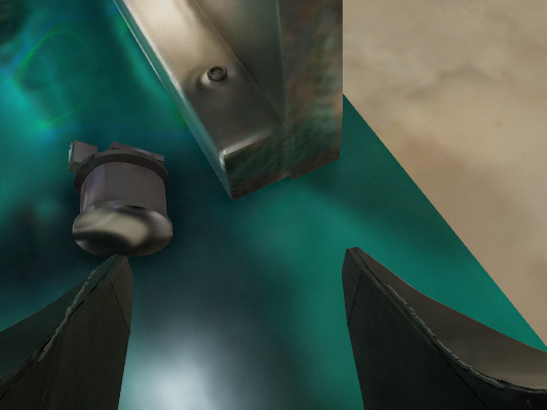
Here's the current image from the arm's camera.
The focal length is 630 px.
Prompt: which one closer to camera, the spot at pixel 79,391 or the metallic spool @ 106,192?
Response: The spot at pixel 79,391

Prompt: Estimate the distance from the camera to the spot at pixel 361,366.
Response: About 0.137 m

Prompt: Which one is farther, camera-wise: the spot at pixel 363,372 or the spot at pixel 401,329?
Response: The spot at pixel 363,372

